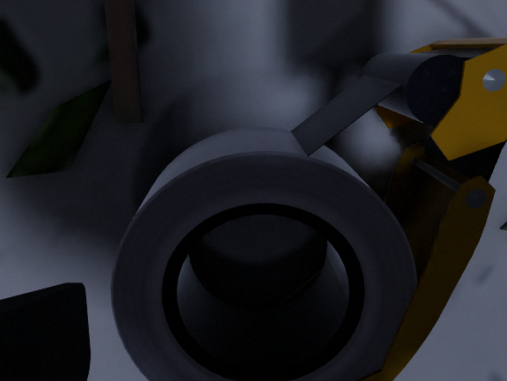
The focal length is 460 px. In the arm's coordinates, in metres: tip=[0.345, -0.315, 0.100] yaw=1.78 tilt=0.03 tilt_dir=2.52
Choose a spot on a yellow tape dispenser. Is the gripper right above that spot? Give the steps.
Yellow tape dispenser: pixel (385, 301)
Going straight down, the gripper lands at: (266, 178)
Error right in the image ≈ 0.042 m
Error up in the image ≈ -0.046 m
Image right, in the arm's axes = (cos(yaw), sin(yaw)) = (cos(1.78), sin(1.78)) = (-0.208, 0.978)
Image up, in the arm's axes = (-sin(yaw), cos(yaw)) = (-0.978, -0.208)
Move = error right × image right + error up × image up = 0.042 × (-0.208, 0.978) + (-0.046) × (-0.978, -0.208) = (0.036, 0.051) m
Target = tip + move = (0.345, -0.315) + (0.036, 0.051) = (0.381, -0.264) m
Distance to move = √(0.036² + 0.051²) = 0.062 m
Lined up (within 0.02 m)? 0.062 ≥ 0.02, so no
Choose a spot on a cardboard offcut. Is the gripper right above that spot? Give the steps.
Cardboard offcut: pixel (131, 90)
Going straight down, the gripper lands at: (266, 178)
Error right in the image ≈ -0.052 m
Error up in the image ≈ 0.025 m
Image right, in the arm's axes = (cos(yaw), sin(yaw)) = (cos(1.78), sin(1.78)) = (-0.208, 0.978)
Image up, in the arm's axes = (-sin(yaw), cos(yaw)) = (-0.978, -0.208)
Move = error right × image right + error up × image up = -0.052 × (-0.208, 0.978) + 0.025 × (-0.978, -0.208) = (-0.014, -0.056) m
Target = tip + move = (0.345, -0.315) + (-0.014, -0.056) = (0.331, -0.371) m
Distance to move = √((-0.014)² + (-0.056)²) = 0.058 m
Lined up (within 0.02 m)? 0.058 ≥ 0.02, so no
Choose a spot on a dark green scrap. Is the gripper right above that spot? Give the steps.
Dark green scrap: pixel (51, 147)
Going straight down, the gripper lands at: (266, 178)
Error right in the image ≈ -0.089 m
Error up in the image ≈ 0.000 m
Image right, in the arm's axes = (cos(yaw), sin(yaw)) = (cos(1.78), sin(1.78)) = (-0.208, 0.978)
Image up, in the arm's axes = (-sin(yaw), cos(yaw)) = (-0.978, -0.208)
Move = error right × image right + error up × image up = -0.089 × (-0.208, 0.978) + 0.000 × (-0.978, -0.208) = (0.019, -0.087) m
Target = tip + move = (0.345, -0.315) + (0.019, -0.087) = (0.364, -0.402) m
Distance to move = √(0.019² + (-0.087)²) = 0.089 m
Lined up (within 0.02 m)? 0.089 ≥ 0.02, so no
